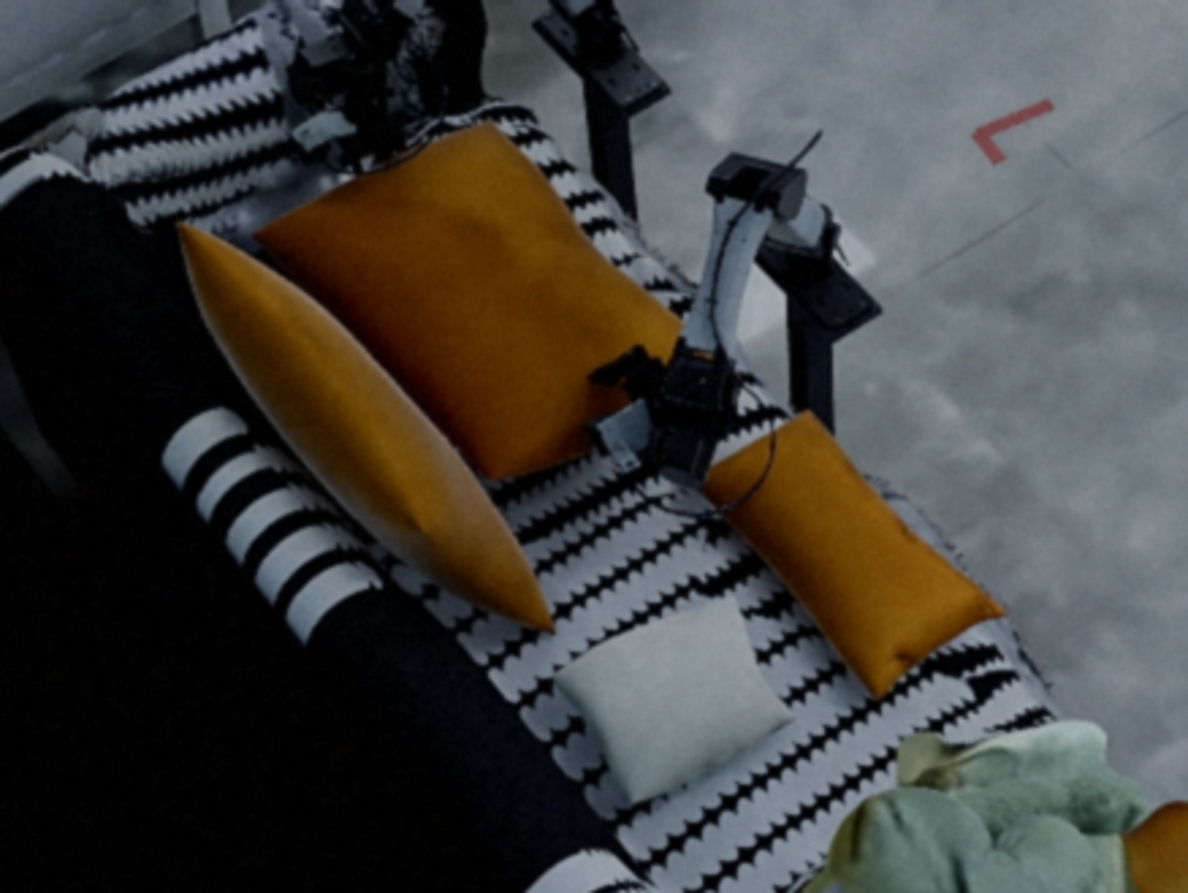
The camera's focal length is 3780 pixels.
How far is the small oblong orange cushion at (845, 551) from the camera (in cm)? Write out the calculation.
Real span ≈ 15.8 cm
Edges: (794, 594), (894, 510)
Span in pixels = √((894 - 794)² + (594 - 510)²) = 131 px
Distance = focal length · real span / span in pixels = 3780 · 15.8 / 131 = 455.9 cm
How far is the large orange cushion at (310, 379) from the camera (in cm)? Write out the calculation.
Real span ≈ 63.1 cm
Edges: (179, 234), (536, 629)
Span in pixels = √((536 - 179)² + (629 - 234)²) = 532 px
Distance = focal length · real span / span in pixels = 3780 · 63.1 / 532 = 448.3 cm
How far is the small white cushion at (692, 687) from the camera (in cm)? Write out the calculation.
Real span ≈ 21.5 cm
Edges: (594, 739), (753, 655)
Span in pixels = √((753 - 594)² + (739 - 655)²) = 180 px
Distance = focal length · real span / span in pixels = 3780 · 21.5 / 180 = 451.5 cm
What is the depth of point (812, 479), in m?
4.546
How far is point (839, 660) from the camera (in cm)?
451.7
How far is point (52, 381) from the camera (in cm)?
478.3
